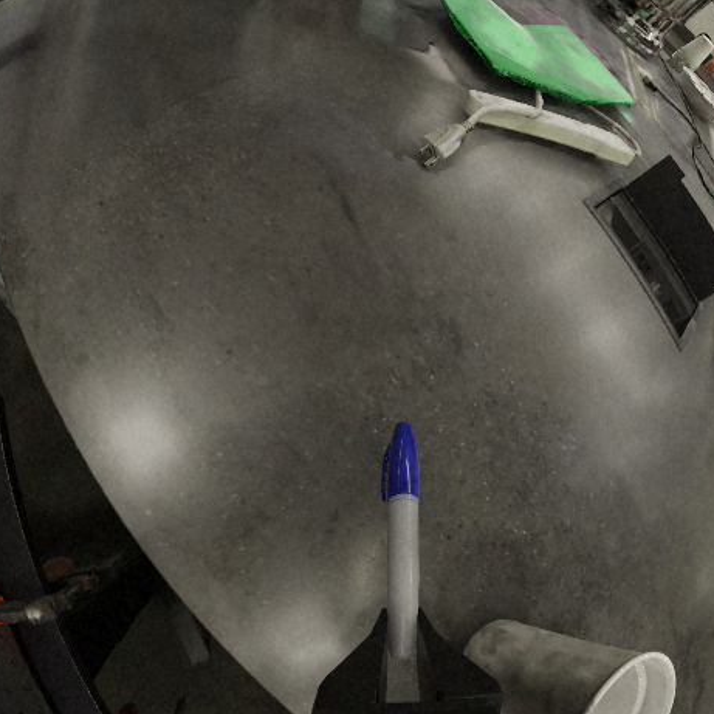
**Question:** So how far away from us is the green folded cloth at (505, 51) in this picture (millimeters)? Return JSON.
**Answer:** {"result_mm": 435}

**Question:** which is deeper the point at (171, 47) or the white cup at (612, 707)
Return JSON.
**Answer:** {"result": "point at (171, 47)"}

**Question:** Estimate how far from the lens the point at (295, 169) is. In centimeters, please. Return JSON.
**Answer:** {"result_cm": 34.4}

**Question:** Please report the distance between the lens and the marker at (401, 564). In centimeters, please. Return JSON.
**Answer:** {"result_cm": 18.7}

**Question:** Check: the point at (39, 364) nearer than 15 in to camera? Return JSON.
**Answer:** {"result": true}

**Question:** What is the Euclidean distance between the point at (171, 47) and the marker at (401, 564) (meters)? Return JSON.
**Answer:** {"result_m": 0.534}

